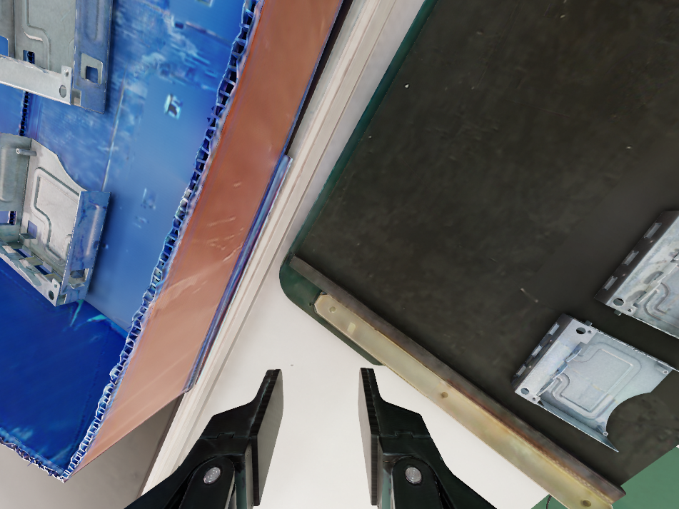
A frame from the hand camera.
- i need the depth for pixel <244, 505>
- About 6.8 cm.
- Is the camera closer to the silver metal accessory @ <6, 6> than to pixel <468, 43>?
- Yes.
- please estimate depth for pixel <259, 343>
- About 50.2 cm.
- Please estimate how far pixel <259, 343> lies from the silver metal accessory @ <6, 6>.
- About 50.0 cm.
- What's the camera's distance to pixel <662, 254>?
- About 25.9 cm.
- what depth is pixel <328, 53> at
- About 16.2 cm.
